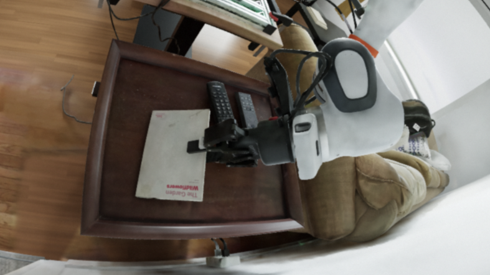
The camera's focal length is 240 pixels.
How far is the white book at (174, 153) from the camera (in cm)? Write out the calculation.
Actual size ~ 12.4 cm
Endpoints: (143, 150), (206, 156)
Size in pixels = sqrt((206 - 143)**2 + (156 - 150)**2) = 63 px
Depth = focal length * actual size / size in pixels = 240 * 12.4 / 63 = 47.2 cm
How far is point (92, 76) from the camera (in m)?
1.166
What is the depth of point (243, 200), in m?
0.523
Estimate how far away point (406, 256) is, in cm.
30.1
